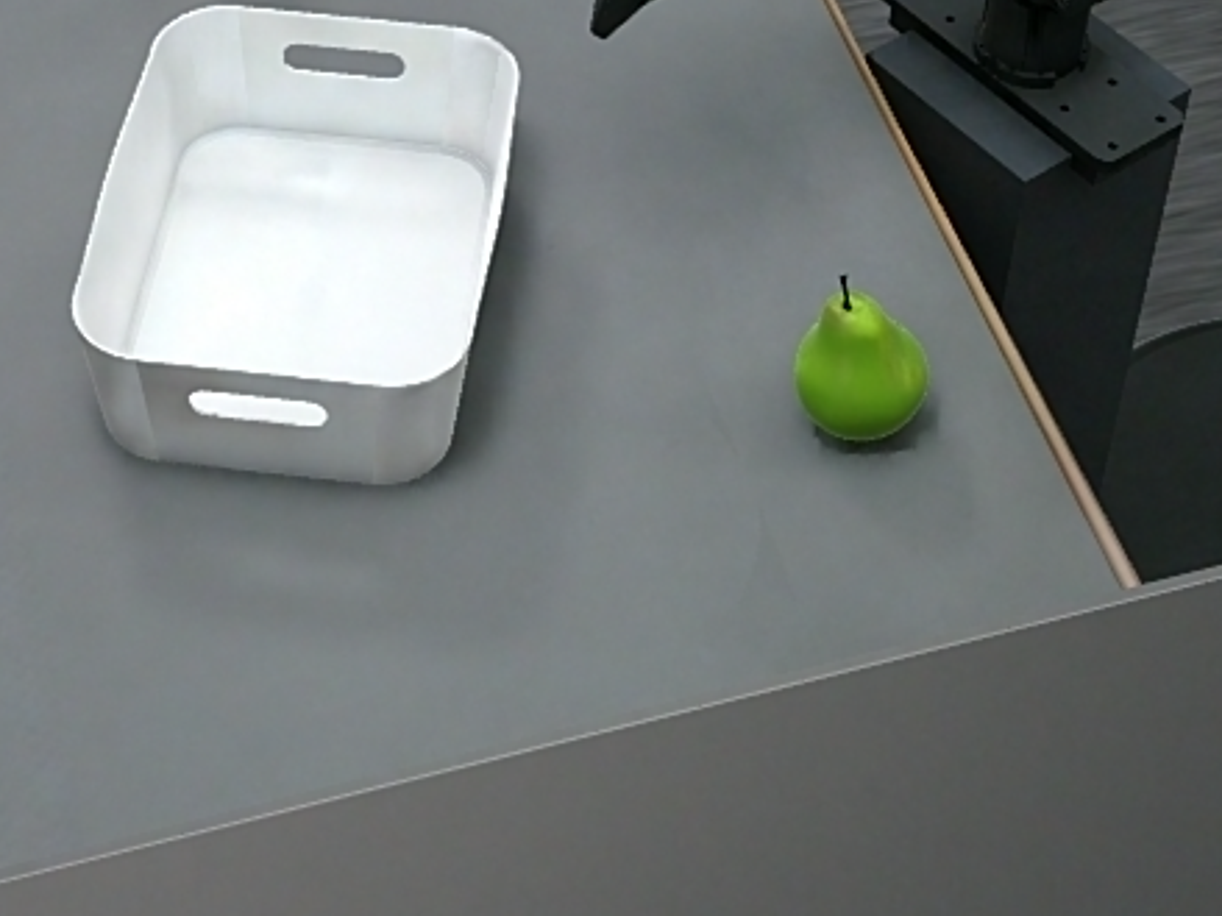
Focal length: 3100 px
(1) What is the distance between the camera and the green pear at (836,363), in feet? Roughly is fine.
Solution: 5
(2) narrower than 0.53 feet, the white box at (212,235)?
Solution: No
